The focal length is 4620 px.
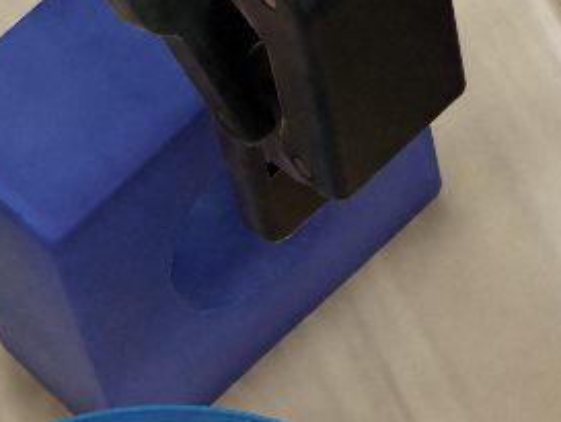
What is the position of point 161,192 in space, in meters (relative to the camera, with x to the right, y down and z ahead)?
(-0.019, -0.003, 0.748)

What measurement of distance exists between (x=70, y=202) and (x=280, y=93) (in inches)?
2.96

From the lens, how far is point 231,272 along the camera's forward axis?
2.596 ft

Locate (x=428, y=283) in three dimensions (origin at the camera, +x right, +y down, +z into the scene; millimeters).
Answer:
(26, 13, 809)

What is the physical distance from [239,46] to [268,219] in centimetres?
4.7

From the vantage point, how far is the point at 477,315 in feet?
2.637

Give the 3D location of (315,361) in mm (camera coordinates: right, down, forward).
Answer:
(6, 26, 804)

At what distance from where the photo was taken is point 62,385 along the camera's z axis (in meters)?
0.794

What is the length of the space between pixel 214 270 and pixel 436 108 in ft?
0.366

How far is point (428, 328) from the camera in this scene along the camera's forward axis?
804 mm

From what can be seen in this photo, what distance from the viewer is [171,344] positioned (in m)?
0.780

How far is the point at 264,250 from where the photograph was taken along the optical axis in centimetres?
79.3

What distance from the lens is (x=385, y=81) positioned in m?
0.671

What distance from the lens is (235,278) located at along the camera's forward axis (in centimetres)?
79.0

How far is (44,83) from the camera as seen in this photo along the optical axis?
2.457 ft
